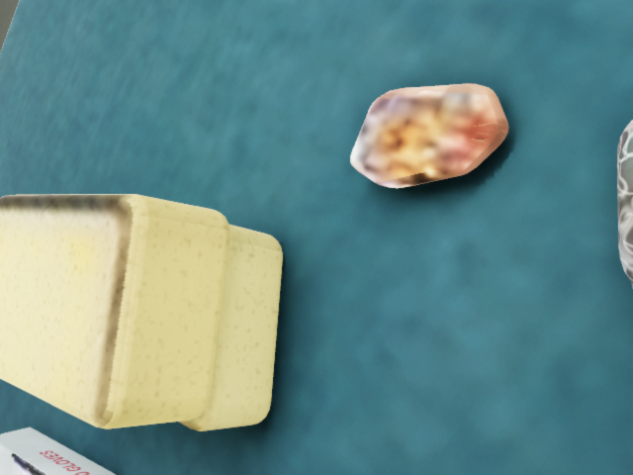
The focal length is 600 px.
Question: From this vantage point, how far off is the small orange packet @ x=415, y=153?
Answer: 16.7 centimeters.

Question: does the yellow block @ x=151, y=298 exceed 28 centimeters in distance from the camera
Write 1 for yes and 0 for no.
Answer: 0

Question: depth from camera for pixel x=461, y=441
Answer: 16.2 centimeters.

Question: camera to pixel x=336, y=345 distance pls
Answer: 19.4 centimeters.

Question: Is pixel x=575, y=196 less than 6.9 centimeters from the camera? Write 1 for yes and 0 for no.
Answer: 0

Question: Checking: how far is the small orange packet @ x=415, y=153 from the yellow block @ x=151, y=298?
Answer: 8.4 centimeters.

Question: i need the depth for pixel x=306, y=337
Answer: 20.3 centimeters.

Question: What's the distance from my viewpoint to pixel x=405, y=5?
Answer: 19.4 centimeters.

